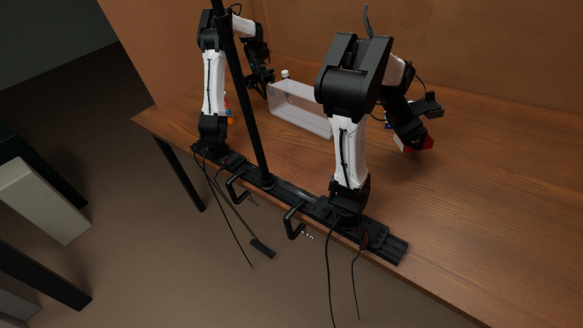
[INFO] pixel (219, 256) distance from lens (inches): 61.4
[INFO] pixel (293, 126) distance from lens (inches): 42.4
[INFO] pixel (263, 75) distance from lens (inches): 42.6
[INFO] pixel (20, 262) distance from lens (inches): 45.4
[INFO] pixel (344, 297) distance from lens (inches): 51.8
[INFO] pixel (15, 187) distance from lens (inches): 57.2
